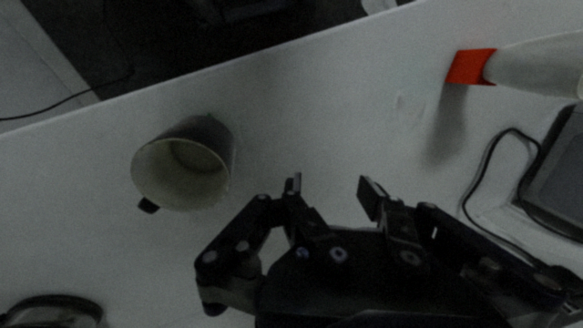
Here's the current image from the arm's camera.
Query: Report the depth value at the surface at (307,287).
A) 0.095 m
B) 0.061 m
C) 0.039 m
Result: B
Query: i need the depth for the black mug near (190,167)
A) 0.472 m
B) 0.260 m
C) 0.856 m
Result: B
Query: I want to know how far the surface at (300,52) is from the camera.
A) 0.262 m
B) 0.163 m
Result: A
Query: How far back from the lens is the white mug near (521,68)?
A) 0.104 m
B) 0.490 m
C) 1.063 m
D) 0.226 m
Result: D
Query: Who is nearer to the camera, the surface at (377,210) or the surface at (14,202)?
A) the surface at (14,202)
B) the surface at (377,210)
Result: B
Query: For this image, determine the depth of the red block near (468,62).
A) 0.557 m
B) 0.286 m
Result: B
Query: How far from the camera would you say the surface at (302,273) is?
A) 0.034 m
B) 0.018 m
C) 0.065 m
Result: C
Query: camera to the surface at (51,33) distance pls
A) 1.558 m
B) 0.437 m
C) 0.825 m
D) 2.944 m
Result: C
